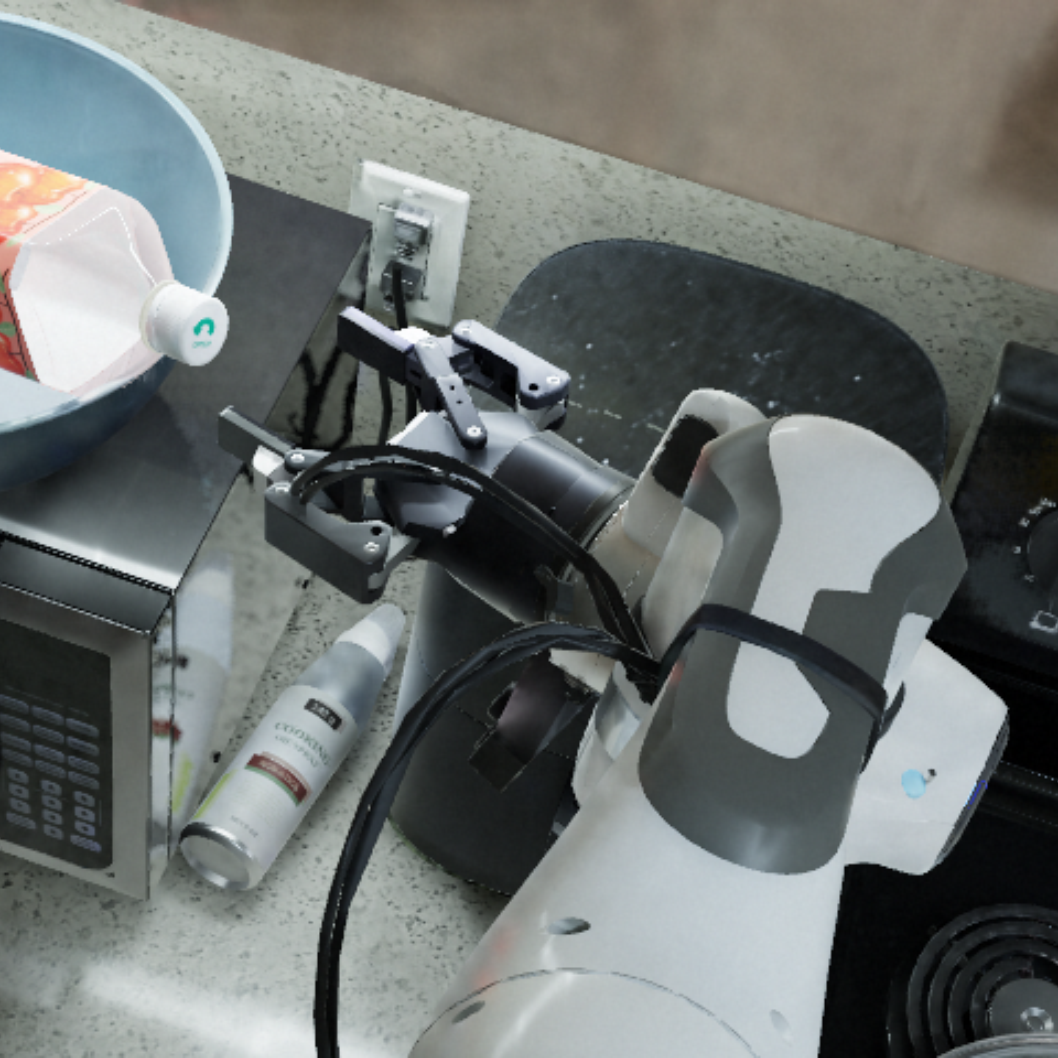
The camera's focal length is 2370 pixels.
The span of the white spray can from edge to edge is 0.05 m.
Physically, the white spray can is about 0.21 m in length.
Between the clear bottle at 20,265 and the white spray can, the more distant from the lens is the white spray can.
